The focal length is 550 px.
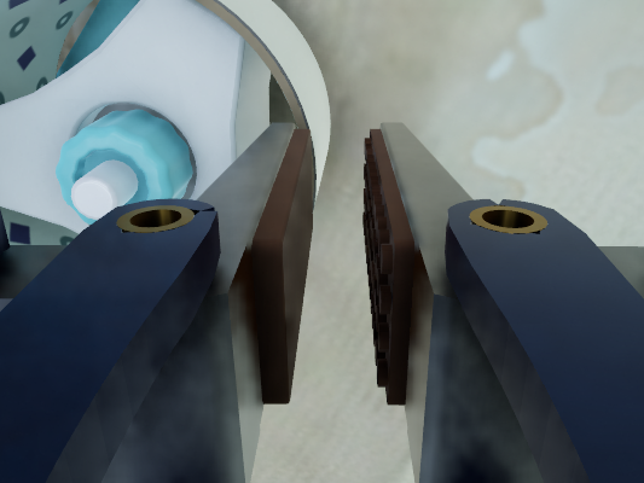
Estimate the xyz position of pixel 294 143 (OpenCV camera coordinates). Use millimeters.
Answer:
(-5, -16, 91)

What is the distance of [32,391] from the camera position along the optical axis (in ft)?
0.081

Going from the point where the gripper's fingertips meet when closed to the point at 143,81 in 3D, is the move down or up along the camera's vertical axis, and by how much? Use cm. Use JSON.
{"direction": "up", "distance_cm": 2.1}

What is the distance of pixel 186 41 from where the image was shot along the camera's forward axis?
107 mm

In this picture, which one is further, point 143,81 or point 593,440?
point 143,81

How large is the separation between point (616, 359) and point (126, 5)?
155 millimetres

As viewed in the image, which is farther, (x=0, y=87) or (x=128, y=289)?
(x=0, y=87)

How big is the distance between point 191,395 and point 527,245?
2.9cm

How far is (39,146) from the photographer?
4.71 inches

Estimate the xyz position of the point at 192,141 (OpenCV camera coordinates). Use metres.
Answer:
(-0.027, -0.021, 0.116)

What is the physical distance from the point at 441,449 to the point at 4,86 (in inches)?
5.18

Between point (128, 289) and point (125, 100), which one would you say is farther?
point (125, 100)

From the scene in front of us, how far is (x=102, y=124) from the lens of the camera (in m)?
0.108

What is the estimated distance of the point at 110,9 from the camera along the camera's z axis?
14.8cm

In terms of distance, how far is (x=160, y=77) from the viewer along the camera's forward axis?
0.111m

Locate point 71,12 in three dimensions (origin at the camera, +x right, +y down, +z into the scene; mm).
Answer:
(-63, -58, 140)

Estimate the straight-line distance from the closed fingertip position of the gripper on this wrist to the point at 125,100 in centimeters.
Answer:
4.8

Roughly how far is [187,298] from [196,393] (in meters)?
0.012

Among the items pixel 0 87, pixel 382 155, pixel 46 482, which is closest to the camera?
pixel 46 482

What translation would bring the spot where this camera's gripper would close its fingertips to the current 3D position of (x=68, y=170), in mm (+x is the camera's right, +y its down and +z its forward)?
(-53, -3, 6)

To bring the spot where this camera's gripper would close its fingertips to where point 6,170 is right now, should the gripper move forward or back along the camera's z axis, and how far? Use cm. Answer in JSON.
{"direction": "forward", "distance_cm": 1.9}

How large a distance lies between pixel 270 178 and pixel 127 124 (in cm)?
5.1

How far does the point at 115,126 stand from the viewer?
10.6cm

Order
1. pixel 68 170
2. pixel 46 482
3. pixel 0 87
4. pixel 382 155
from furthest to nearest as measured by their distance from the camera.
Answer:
pixel 0 87 > pixel 68 170 > pixel 382 155 > pixel 46 482

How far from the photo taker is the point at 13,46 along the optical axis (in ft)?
0.414

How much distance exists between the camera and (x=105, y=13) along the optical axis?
0.149m

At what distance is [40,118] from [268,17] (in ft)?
0.175
